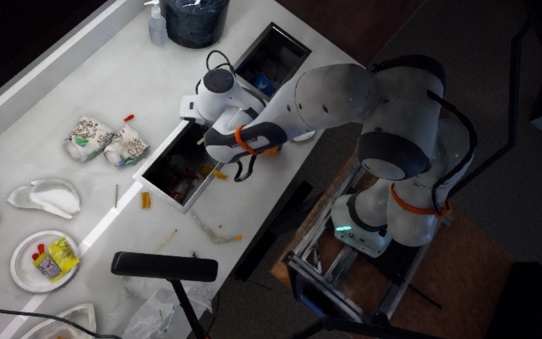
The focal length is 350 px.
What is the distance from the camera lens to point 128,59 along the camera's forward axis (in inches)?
43.95

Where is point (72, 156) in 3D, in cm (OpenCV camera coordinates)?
(-55.9, -3.7, 98.2)

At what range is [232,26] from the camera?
4.096 ft

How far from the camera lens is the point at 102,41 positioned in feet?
3.573

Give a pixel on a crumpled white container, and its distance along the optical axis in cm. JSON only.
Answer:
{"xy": [54, 194], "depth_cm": 95.1}

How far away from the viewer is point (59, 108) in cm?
102.0

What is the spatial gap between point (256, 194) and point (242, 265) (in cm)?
79.0

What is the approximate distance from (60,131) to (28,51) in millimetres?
662

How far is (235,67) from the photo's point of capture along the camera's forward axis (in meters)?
1.202

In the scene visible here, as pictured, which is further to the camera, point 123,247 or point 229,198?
point 229,198

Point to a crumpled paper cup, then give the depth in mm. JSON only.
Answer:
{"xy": [132, 144], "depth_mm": 1007}

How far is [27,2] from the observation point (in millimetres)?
375

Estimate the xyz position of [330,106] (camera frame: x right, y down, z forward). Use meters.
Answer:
(0.096, -0.101, 0.559)

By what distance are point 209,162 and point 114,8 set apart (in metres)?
0.634

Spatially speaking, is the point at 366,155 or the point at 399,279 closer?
the point at 366,155

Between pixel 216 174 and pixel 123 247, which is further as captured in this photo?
pixel 216 174

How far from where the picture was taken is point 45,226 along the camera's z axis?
926 mm

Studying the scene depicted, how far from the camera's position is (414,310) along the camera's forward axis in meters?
1.160

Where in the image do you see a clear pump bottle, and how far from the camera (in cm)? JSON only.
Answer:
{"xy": [162, 38], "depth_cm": 112.0}

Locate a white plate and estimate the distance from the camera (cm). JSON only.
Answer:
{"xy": [40, 281], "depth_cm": 88.3}

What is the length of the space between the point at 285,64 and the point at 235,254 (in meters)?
0.916
